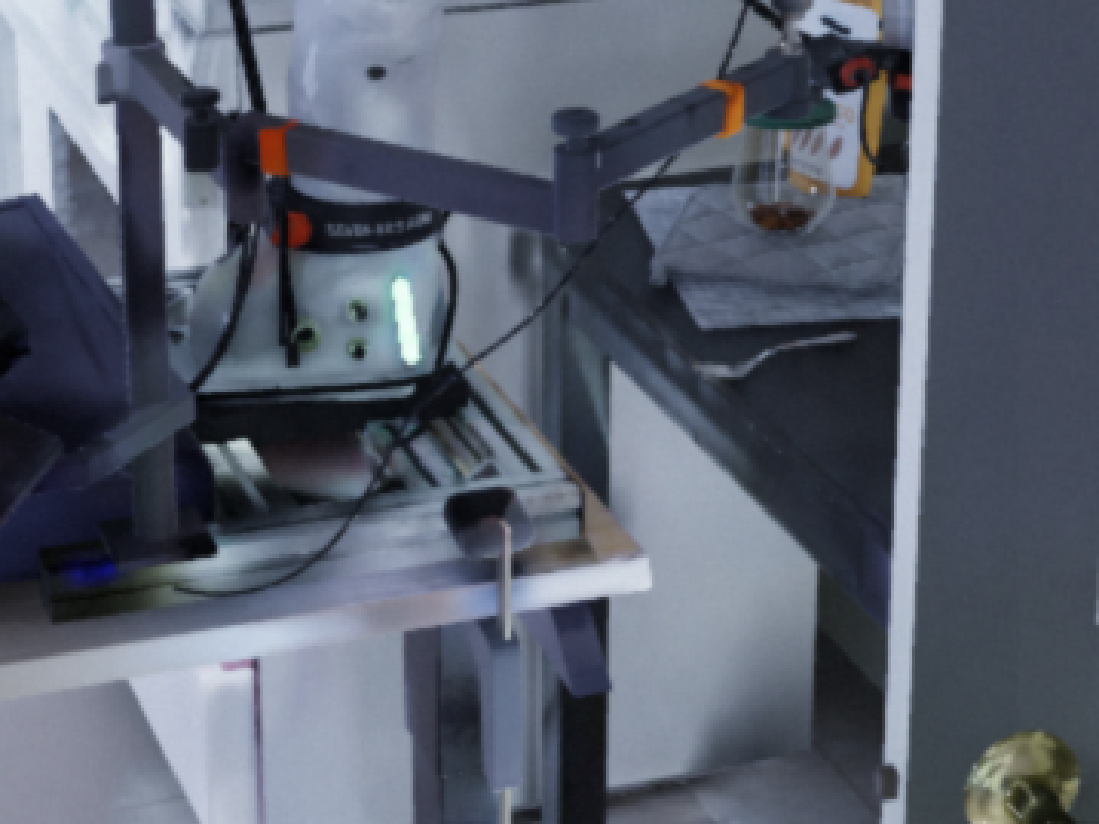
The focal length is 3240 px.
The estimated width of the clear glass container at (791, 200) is 0.09 meters.
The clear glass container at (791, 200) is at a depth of 2.77 meters.
